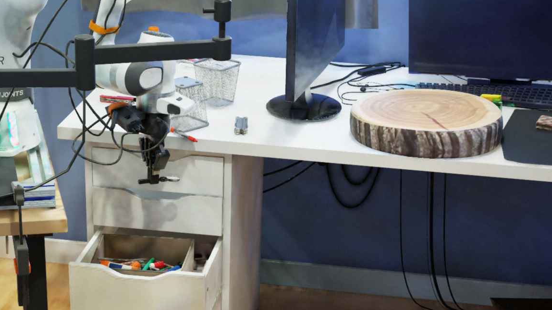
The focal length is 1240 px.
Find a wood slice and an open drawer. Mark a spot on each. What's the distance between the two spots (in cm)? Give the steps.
Wood slice: at (447, 113), depth ≈ 293.9 cm
Open drawer: at (109, 293), depth ≈ 288.3 cm
Difference across the image ≈ 90.2 cm
Depth difference = 293.9 - 288.3 = 5.6 cm
Total distance = √(difference across the image² + depth difference²) = √(90.2² + 5.6²) = 90.4 cm
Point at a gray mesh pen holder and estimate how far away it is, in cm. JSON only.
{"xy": [219, 101], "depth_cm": 312.2}
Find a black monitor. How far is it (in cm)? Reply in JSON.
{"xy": [319, 0], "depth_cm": 298.0}
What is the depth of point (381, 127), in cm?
285.1
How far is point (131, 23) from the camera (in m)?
3.640
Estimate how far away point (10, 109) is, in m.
2.493
